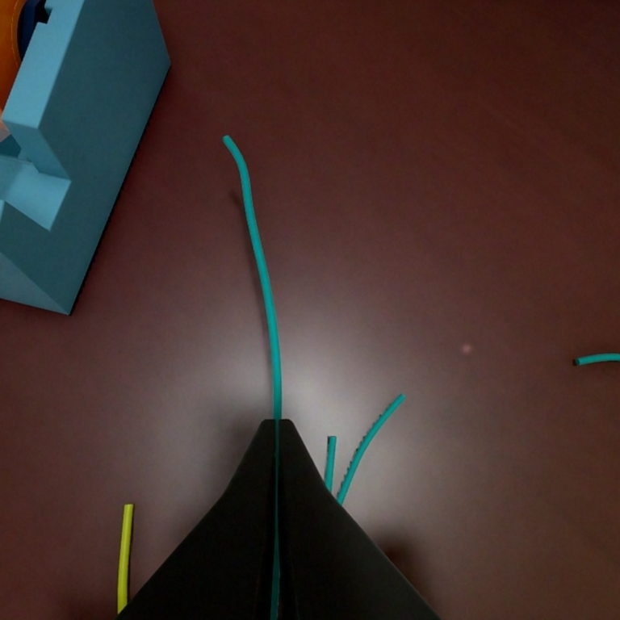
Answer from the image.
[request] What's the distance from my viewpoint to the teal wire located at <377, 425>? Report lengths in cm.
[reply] roughly 14.9 centimetres
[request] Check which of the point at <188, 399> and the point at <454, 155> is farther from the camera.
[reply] the point at <454, 155>
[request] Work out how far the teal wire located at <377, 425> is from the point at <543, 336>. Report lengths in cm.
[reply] roughly 7.3 centimetres
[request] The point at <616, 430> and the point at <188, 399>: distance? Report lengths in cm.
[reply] roughly 15.1 centimetres
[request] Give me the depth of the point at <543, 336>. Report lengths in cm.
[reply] roughly 16.7 centimetres
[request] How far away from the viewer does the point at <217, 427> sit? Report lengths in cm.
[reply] roughly 15.0 centimetres
